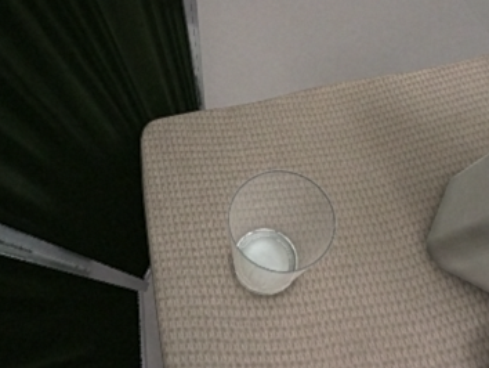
Query: The clear cup width? Reply in plain English.
Result: 9.2 centimeters wide.
